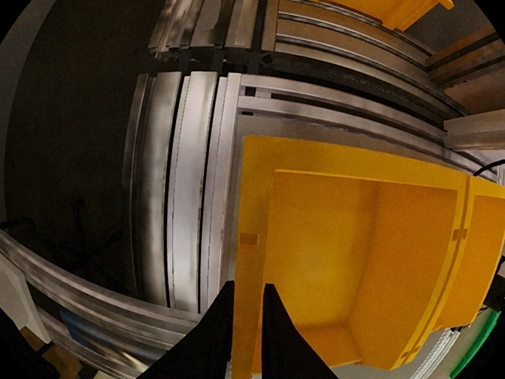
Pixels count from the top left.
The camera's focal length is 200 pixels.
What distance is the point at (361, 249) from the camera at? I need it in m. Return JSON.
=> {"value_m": 0.15}
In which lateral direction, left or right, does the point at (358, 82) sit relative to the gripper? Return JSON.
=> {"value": "right"}
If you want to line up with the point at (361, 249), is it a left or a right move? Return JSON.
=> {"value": "right"}
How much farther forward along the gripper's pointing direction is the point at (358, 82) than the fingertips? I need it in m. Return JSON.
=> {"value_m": 0.11}
